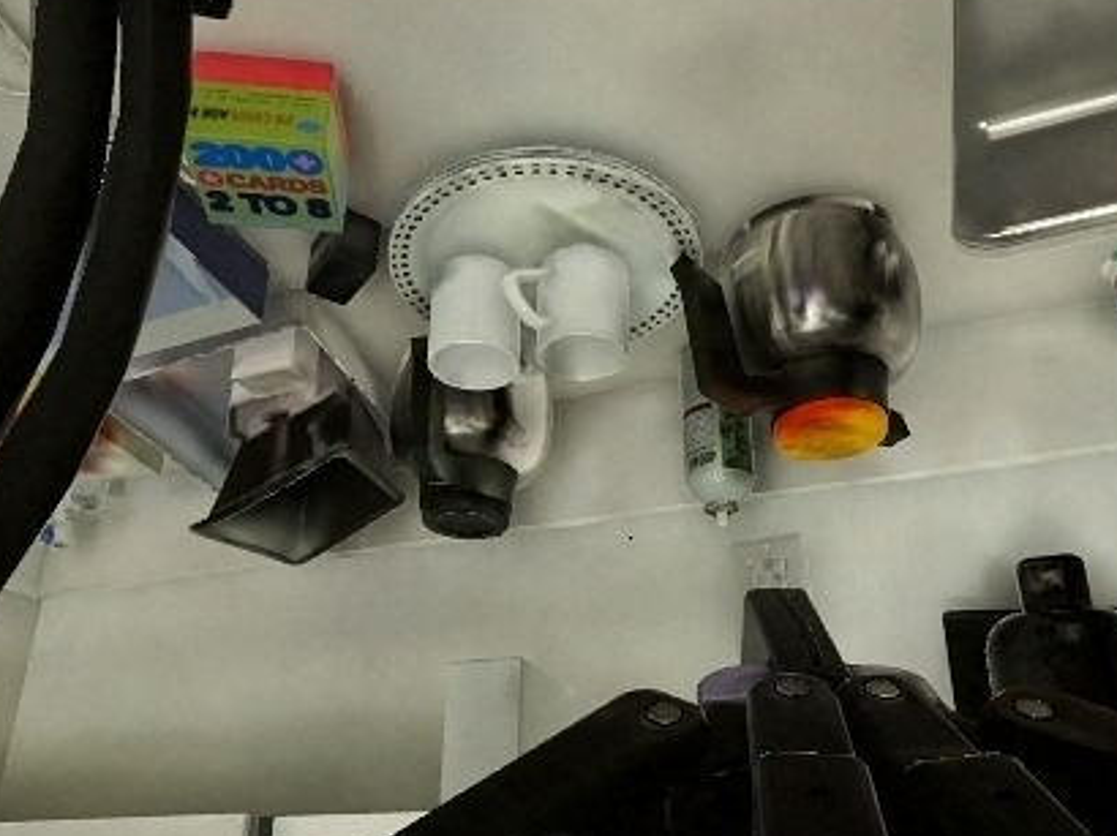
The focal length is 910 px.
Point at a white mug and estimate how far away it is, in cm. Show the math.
Position in the image: (587, 341)
Opposite edges: (553, 253), (608, 375)
Size in the image = sqrt((608 - 553)^2 + (375 - 253)^2) = 134 px
Real size: about 10.9 cm
Depth = focal length * real size / size in the image = 910 * 10.9 / 134 = 74.0 cm
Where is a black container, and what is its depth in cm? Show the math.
Position in the image: (284, 475)
Opposite edges: (211, 539), (383, 435)
Size in the image = sqrt((383 - 211)^2 + (539 - 435)^2) = 201 px
Real size: about 20.3 cm
Depth = focal length * real size / size in the image = 910 * 20.3 / 201 = 91.9 cm
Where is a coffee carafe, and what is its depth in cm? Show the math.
Position in the image: (802, 341)
Opposite edges: (681, 301), (920, 325)
Size in the image = sqrt((920 - 681)^2 + (325 - 301)^2) = 240 px
Real size: about 18.8 cm
Depth = focal length * real size / size in the image = 910 * 18.8 / 240 = 71.3 cm
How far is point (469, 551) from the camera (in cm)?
102.3
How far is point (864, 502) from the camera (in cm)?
88.4
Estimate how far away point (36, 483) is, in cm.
6.2
